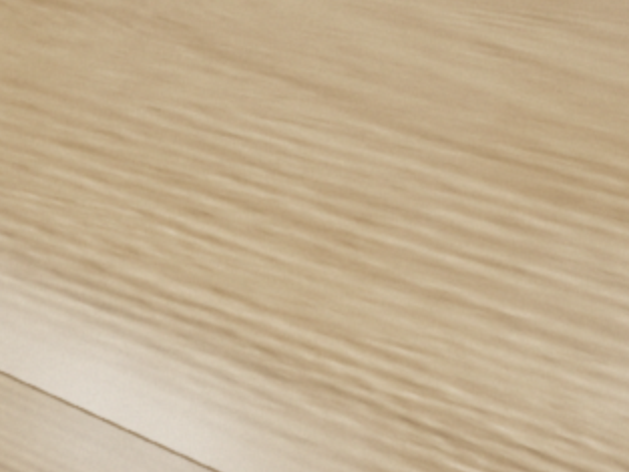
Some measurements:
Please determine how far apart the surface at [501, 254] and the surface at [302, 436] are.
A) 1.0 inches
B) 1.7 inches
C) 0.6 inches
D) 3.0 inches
B)
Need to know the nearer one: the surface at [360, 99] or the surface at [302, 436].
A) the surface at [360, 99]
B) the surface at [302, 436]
B)
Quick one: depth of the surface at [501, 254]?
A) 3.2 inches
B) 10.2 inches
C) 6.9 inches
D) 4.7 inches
A)
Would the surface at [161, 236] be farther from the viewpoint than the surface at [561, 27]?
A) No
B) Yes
A)
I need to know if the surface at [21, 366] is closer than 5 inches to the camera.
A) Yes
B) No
A)
